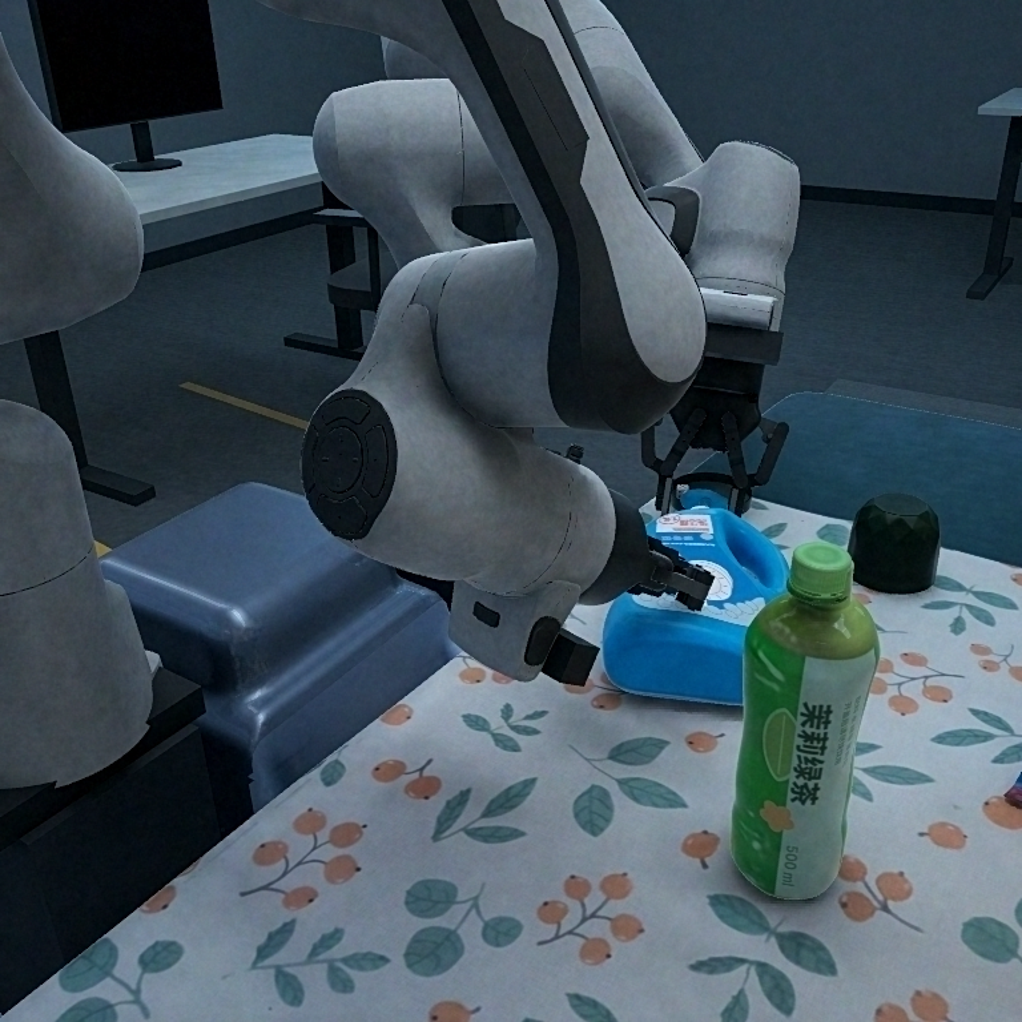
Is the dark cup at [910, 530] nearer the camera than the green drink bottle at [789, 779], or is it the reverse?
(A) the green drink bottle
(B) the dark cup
A
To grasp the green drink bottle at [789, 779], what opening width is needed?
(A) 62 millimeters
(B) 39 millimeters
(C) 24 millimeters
A
